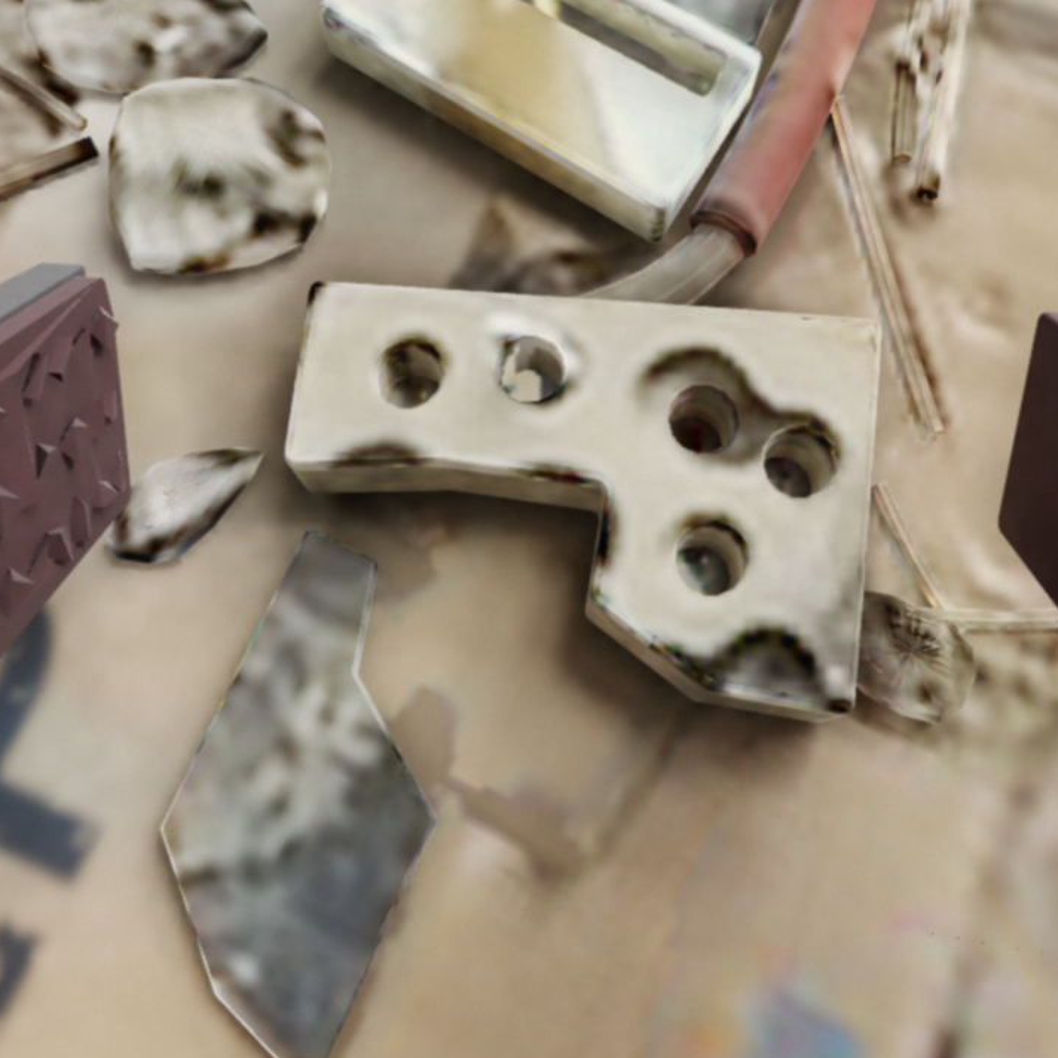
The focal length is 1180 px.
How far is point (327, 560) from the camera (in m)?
0.114
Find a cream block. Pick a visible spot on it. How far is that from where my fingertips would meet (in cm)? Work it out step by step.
Where the fingertips would meet: pixel (575, 407), depth: about 9.7 cm
Cream block: pixel (711, 449), depth: about 11.7 cm
Forward = object depth - fingertip depth = 11.7 - 9.7 = 2.0 cm
Right of the fingertips: about 1.4 cm
Down from the fingertips: about 0.3 cm
Total distance = sqrt(forward^2 + right^2 + down^2) = sqrt(2.0^2 + 1.4^2 + 0.3^2) = 2.5 cm
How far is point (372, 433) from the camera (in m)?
0.108
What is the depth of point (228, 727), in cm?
11.0
